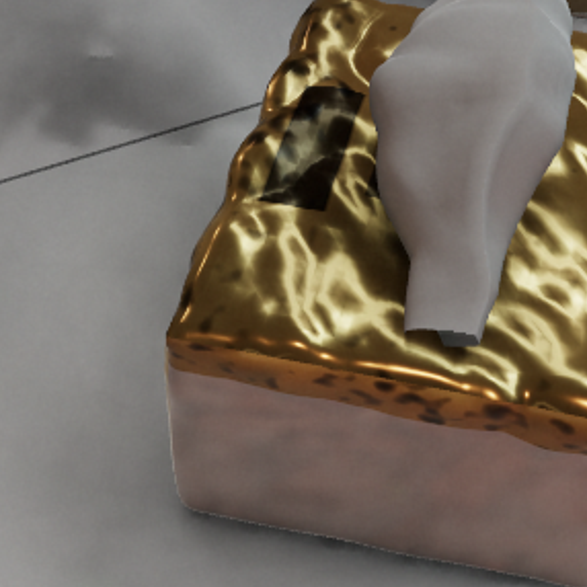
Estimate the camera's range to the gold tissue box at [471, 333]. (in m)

Around 0.218m

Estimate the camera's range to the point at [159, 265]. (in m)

Around 0.328m

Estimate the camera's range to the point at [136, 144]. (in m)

Around 0.363m

